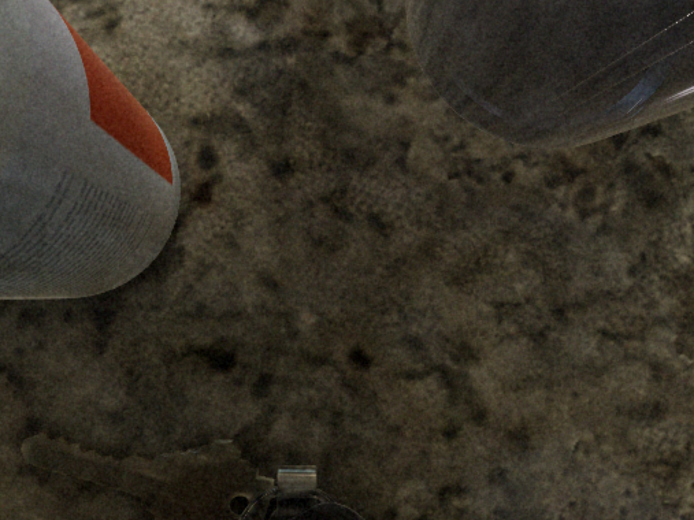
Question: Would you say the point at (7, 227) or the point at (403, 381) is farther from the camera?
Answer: The point at (403, 381)

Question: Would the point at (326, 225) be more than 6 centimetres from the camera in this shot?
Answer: Yep

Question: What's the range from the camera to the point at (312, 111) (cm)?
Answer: About 14.4 centimetres

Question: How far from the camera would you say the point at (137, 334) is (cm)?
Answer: About 13.8 centimetres

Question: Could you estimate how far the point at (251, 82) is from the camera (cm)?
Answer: About 14.3 centimetres

